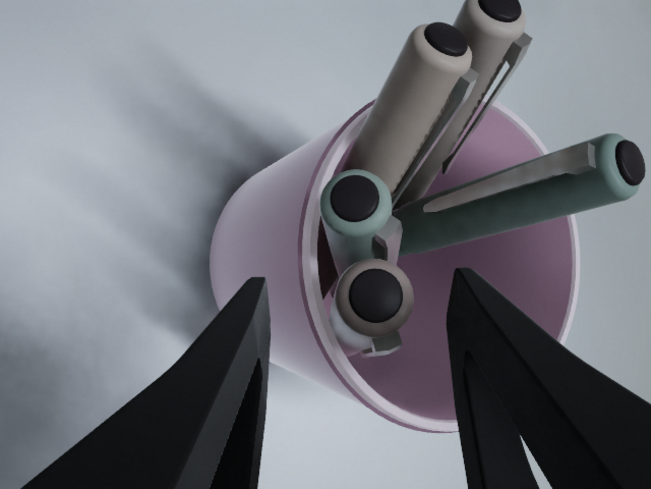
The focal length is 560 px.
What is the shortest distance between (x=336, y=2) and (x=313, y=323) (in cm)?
16.7

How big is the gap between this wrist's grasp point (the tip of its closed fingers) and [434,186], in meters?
0.111

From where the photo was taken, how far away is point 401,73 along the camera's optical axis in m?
0.113

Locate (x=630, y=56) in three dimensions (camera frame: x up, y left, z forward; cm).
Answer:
(11.2, -18.2, 33.4)

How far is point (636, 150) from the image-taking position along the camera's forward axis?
0.359 feet

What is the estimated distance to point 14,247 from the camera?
18.4cm

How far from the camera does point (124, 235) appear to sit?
0.199 m

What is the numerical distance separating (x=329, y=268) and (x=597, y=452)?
0.115m

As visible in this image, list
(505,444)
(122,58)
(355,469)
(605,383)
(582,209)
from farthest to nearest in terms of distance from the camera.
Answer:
1. (355,469)
2. (122,58)
3. (582,209)
4. (505,444)
5. (605,383)

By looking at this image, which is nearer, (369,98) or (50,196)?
(50,196)

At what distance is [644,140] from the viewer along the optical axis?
0.336 meters

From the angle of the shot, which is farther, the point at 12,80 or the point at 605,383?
the point at 12,80

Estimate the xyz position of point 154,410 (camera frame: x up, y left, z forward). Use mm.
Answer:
(-18, 19, 63)

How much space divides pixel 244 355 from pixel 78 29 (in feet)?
0.536

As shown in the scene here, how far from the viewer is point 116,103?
0.200m

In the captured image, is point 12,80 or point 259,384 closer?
point 259,384

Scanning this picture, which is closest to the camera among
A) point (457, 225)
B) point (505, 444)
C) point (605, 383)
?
point (605, 383)

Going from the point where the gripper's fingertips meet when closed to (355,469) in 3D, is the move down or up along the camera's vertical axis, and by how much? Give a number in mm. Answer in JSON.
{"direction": "down", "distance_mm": 84}

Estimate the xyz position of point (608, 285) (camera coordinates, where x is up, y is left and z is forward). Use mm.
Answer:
(-23, -159, 314)

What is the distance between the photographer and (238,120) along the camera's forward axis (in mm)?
220

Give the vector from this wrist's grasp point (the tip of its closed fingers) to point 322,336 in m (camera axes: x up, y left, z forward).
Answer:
(-0.011, 0.007, 0.022)

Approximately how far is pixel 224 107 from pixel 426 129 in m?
0.118

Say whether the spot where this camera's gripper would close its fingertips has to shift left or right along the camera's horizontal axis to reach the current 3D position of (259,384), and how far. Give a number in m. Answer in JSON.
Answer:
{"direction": "left", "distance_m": 0.017}

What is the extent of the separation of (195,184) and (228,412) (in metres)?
0.150

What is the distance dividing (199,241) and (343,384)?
97mm

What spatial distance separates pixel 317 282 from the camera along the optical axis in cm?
12.7

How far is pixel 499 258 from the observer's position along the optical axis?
7.58 inches
